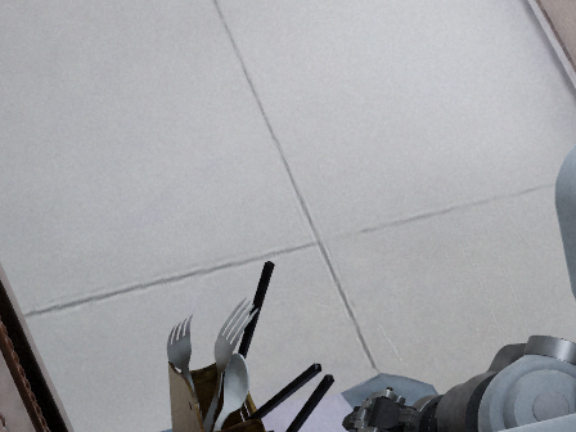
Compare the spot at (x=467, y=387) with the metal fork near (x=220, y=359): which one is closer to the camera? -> The closer one is the spot at (x=467, y=387).
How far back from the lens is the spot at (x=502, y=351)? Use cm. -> Looks like 200 centimeters.
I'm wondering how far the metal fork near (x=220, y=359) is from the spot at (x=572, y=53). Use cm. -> I'd say 108 centimeters.
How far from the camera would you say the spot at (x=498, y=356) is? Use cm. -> Depth: 201 centimeters.
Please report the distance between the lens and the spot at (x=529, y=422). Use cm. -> It's roughly 189 centimeters from the lens.
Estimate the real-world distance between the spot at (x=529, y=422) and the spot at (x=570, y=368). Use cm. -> My estimate is 6 centimeters.
